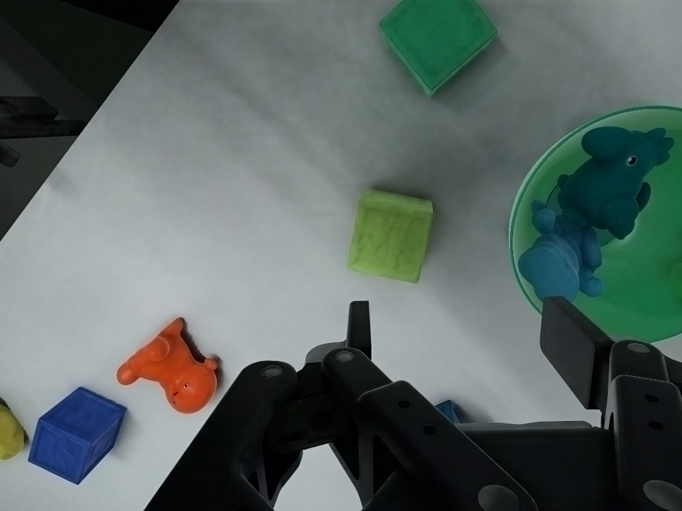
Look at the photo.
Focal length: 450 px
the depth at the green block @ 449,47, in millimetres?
The depth is 287 millimetres.
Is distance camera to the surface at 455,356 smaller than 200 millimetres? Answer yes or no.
No
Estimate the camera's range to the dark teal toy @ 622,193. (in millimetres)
Maybe 293 millimetres.
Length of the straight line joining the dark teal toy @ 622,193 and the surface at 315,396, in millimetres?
Close to 274 millimetres.
